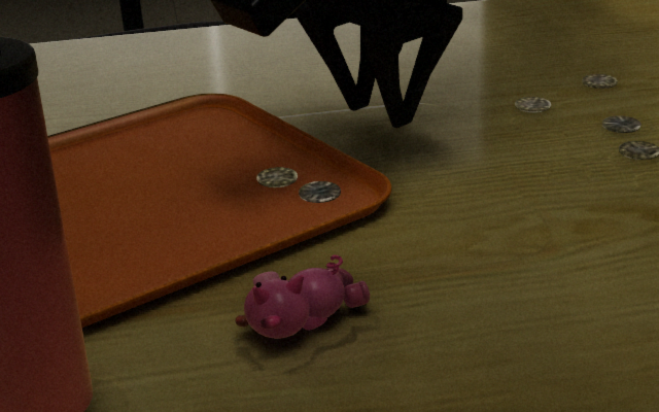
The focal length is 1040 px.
[request] Camera distance of the silver coin seen at x=539, y=103? I need it in centimeters. Digits only.
[reply] 74
[request] If I'm looking through this camera, how far away is the pink pig toy seen at x=328, y=285? I need it in centimeters. Digits only.
[reply] 50
[request] Which one is closer up, the orange tray seen at x=119, y=196 or the surface at x=469, y=9?
[reply] orange tray seen at x=119, y=196
[request] Camera distance of the surface at x=623, y=193? I need it in centimeters. Digits only.
[reply] 62
